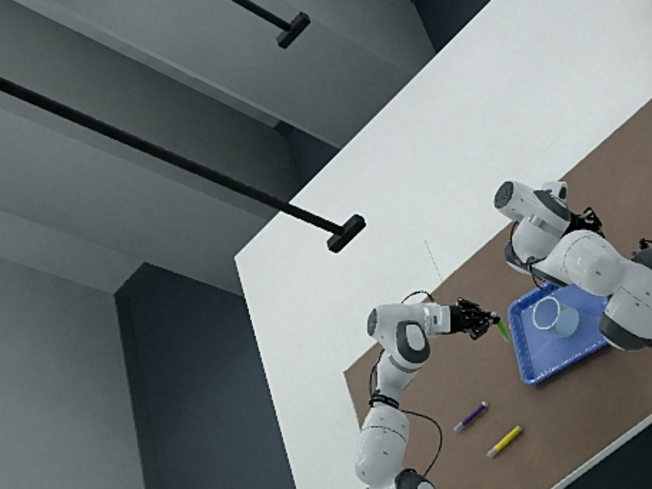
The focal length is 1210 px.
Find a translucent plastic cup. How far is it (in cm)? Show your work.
Pixel: (558, 316)
Edge pixels: (535, 308), (578, 325)
Size in the image = √((578 - 535)² + (325 - 308)²) = 46 px
Actual size ≈ 12.5 cm
Depth = focal length × actual size / size in the image = 1210 × 12.5 / 46 = 328.8 cm
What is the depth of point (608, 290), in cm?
242.6
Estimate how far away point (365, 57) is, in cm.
464.8
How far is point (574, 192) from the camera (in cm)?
339.2
